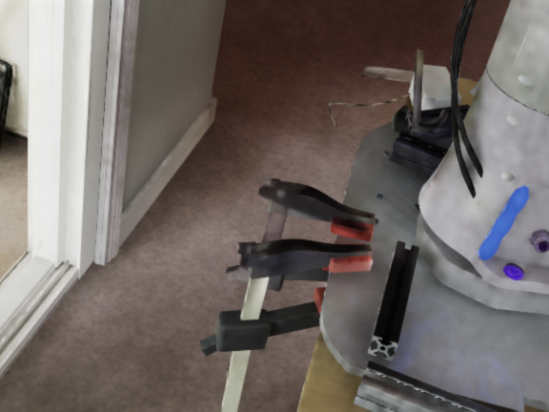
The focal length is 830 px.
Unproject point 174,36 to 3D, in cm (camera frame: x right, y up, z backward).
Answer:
(-20.7, 35.2, -172.9)

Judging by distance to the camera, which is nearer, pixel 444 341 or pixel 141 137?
pixel 444 341

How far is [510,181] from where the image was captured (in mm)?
651

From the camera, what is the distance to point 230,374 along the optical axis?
77.9 cm

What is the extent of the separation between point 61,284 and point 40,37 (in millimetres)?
507

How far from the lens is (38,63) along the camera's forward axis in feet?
4.674

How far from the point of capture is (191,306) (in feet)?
5.544

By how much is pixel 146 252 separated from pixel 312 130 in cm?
70.9

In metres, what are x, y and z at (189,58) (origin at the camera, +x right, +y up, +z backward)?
(-0.193, 0.333, -1.883)

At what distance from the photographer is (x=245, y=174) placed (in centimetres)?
208.3

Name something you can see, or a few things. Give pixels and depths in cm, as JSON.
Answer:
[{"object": "black clamp", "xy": [269, 261], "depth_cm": 68.8}]

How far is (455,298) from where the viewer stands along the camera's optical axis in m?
0.714

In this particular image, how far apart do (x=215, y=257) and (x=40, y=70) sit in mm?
588

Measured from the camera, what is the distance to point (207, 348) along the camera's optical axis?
745mm

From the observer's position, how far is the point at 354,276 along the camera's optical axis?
2.351ft

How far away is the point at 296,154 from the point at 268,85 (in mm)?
350

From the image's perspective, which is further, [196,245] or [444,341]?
[196,245]

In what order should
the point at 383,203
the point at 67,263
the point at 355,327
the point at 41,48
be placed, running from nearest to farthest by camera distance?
the point at 355,327 < the point at 383,203 < the point at 41,48 < the point at 67,263
